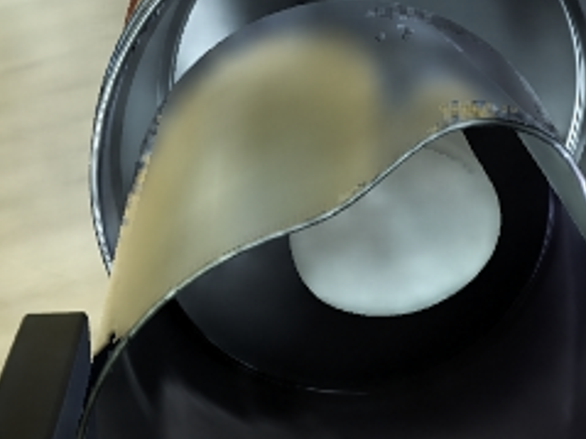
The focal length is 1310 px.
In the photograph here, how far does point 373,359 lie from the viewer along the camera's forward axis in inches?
9.07

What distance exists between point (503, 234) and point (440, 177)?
0.047 metres

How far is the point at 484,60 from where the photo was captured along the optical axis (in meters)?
0.192

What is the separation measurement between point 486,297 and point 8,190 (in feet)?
0.500

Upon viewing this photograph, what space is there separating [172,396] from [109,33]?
139mm

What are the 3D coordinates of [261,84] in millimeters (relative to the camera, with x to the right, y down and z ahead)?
(-4, -18, 174)

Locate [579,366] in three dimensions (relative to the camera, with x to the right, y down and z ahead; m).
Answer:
(0.042, 0.022, 0.194)

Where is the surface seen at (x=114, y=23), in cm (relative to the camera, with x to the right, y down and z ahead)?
(-4.3, -4.7, 31.8)

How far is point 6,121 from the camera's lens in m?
0.327

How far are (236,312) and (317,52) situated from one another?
62 millimetres

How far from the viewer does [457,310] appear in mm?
227

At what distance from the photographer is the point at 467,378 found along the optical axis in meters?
0.225

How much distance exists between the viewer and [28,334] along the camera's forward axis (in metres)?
0.142

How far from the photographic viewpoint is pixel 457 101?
0.441ft

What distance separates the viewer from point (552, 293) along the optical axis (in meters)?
0.216

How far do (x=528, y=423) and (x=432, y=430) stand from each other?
0.069ft

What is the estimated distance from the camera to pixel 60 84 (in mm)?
323

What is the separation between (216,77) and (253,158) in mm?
42
